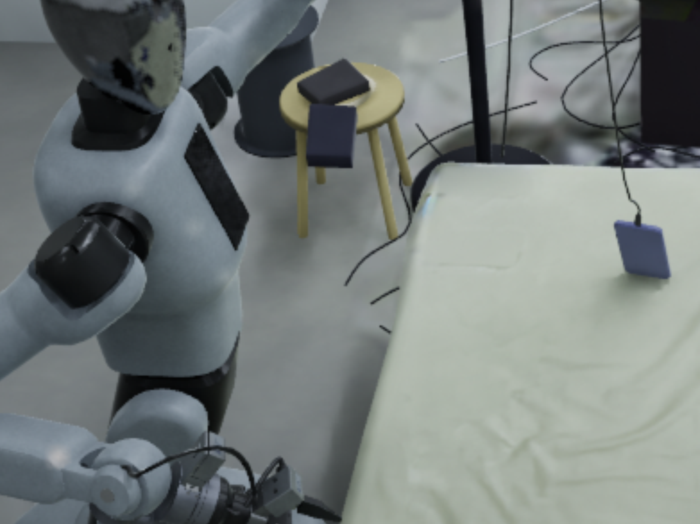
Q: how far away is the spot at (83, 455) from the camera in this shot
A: 6.9 feet from the camera.
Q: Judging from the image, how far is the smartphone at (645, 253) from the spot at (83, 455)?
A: Close to 3.7 feet.
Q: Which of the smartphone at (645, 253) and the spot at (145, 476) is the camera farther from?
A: The farther one is the smartphone at (645, 253).
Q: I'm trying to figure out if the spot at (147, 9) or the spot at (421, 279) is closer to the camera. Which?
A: The spot at (147, 9) is closest.
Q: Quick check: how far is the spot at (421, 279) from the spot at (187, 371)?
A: About 2.3 feet.
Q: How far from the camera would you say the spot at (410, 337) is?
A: Its depth is about 9.4 feet.
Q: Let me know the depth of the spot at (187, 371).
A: Close to 7.9 feet.
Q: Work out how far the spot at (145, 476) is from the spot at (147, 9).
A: About 1.8 feet apart.
